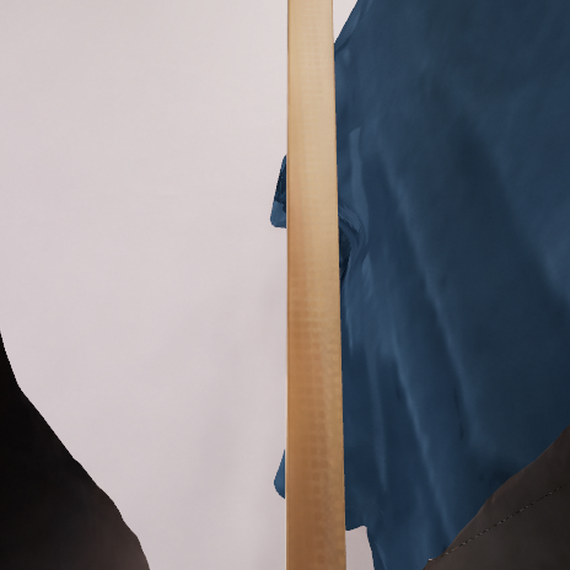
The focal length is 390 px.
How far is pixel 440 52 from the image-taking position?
0.545ft

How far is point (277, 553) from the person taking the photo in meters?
0.369

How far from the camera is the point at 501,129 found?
0.449 ft

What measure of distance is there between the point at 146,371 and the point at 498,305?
0.373m

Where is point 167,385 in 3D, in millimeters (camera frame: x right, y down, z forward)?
(-126, 106, 418)

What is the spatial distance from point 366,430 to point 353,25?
24.2 cm

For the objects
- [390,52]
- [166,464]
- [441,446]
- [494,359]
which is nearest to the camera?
[494,359]

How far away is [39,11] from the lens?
549mm

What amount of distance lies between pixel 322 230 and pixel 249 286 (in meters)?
0.300

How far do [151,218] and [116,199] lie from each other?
2.27 inches

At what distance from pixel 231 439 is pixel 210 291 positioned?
0.151m

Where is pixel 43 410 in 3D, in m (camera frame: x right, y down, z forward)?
(-0.279, 0.145, 0.449)

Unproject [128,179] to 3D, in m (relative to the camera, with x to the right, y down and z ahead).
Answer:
(-0.191, -0.128, 0.469)

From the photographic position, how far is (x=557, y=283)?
119mm

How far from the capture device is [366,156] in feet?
0.706

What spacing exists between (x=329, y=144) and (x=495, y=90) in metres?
0.067

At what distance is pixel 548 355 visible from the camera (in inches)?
4.62

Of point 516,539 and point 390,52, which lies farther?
point 390,52

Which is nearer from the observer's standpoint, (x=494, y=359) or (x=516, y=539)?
(x=516, y=539)

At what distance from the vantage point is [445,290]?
0.169m

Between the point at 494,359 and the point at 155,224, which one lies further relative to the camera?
the point at 155,224

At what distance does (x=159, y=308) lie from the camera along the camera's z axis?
43.4cm

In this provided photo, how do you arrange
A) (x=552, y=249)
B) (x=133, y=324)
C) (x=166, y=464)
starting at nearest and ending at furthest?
(x=552, y=249), (x=166, y=464), (x=133, y=324)
